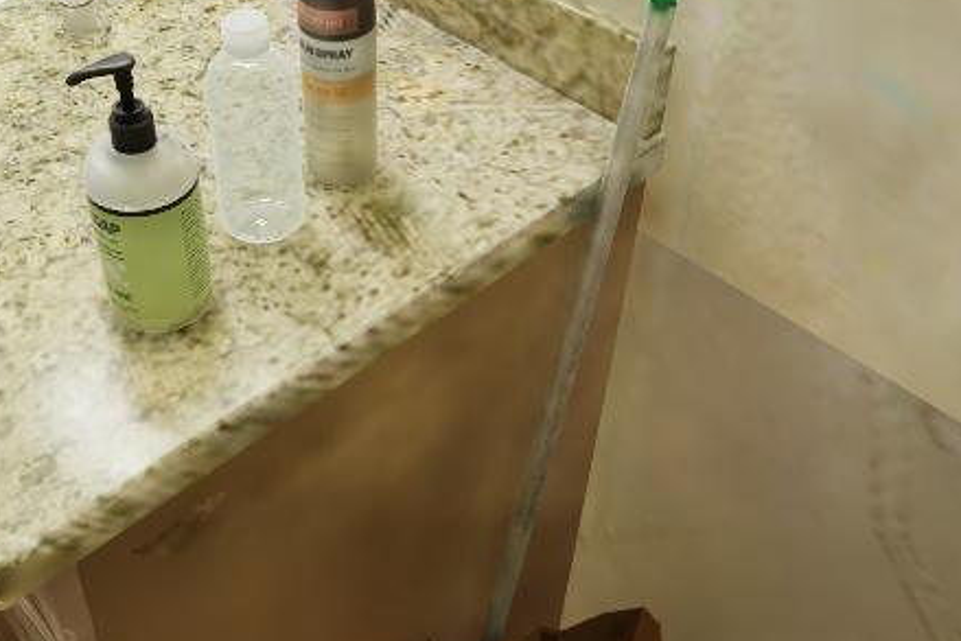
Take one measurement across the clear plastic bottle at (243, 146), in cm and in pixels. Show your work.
Actual size ≈ 5.6 cm
Opposite edges: (212, 149), (299, 141)
Size in pixels = sqrt((299 - 212)^2 + (149 - 141)^2) = 87 px
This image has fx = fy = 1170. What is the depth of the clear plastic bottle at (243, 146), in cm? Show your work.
Depth = focal length * actual size / size in pixels = 1170 * 5.6 / 87 = 75.3 cm
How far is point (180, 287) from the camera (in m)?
0.71
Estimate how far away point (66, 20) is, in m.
1.00
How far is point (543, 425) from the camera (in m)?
0.96
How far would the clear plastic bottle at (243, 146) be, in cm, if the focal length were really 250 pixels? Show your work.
Depth = focal length * actual size / size in pixels = 250 * 5.6 / 87 = 16.1 cm
